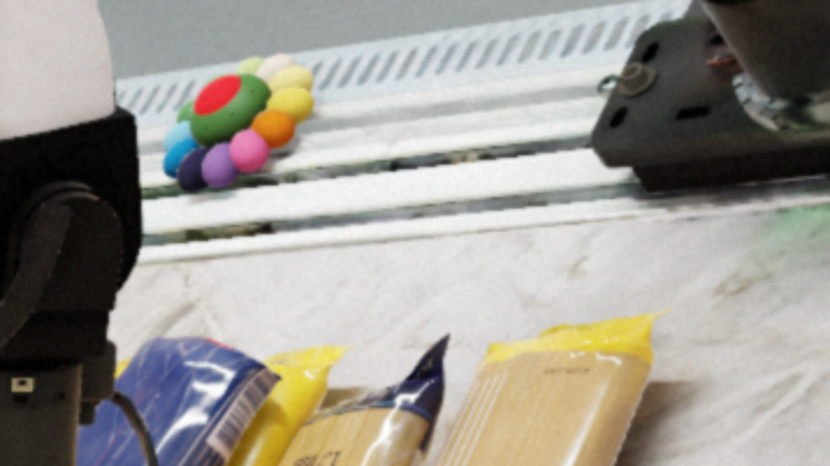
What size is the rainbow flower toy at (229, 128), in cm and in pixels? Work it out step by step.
Actual span ≈ 7.7 cm
Edge pixels: (176, 182), (296, 62)
Span in the image = √((296 - 176)² + (182 - 62)²) = 170 px
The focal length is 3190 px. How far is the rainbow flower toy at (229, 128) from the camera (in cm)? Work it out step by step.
Distance = focal length · actual span / span in the image = 3190 · 7.7 / 170 = 144.5 cm
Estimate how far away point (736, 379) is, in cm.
111.1
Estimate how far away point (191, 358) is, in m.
1.201
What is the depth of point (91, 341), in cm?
100.4
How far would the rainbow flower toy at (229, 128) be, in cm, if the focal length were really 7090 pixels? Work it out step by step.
Distance = focal length · actual span / span in the image = 7090 · 7.7 / 170 = 321.1 cm
